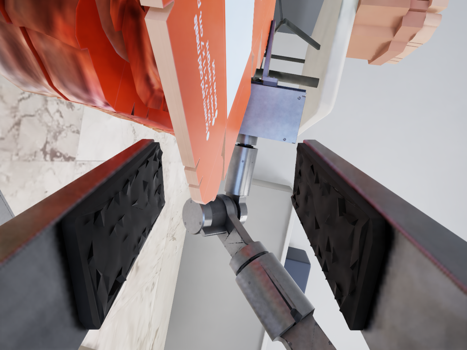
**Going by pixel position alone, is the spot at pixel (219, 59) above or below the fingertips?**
Above.

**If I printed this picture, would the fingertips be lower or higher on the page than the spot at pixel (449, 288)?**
Higher.

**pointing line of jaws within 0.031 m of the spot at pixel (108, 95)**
No.

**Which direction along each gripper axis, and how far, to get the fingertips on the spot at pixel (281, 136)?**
Right: 0.080 m, down: 0.064 m and forward: 0.361 m.

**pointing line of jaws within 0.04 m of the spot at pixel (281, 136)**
No.

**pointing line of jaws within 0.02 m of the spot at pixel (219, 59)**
No.

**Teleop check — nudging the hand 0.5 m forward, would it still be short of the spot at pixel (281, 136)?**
No.

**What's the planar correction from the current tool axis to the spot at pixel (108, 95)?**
Left: 0.072 m and up: 0.020 m.

